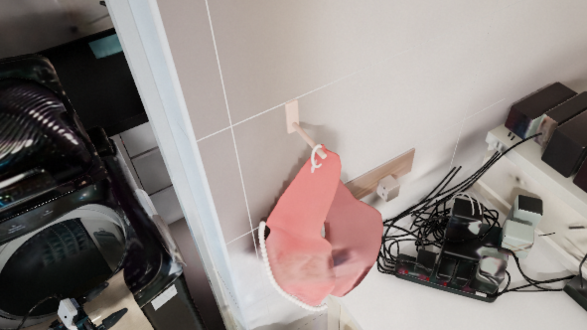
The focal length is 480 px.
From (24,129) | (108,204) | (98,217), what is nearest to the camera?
(24,129)

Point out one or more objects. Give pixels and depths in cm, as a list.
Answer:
- black power strip (408,270): 128.1 cm
- pink cloth (327,202): 88.8 cm

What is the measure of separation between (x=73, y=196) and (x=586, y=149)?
1444mm

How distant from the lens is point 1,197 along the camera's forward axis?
1.369 metres

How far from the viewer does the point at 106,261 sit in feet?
6.253

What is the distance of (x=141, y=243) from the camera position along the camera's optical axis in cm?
136.5

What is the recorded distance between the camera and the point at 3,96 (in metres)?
1.255

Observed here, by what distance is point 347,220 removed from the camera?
104.8 cm

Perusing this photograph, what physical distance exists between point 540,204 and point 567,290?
23.4 cm

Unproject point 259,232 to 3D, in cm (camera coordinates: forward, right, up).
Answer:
(100.5, -7.1, -14.2)

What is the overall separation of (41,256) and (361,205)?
4.236 feet

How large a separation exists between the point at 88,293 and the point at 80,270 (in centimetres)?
83.4

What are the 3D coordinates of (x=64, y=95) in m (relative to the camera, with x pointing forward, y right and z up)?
(1.314, -0.629, 0.189)

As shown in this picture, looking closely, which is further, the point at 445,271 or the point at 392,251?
the point at 392,251

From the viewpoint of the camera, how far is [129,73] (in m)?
2.125

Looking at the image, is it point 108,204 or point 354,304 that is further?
point 108,204

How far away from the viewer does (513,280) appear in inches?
50.37

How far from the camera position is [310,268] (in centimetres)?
100.5
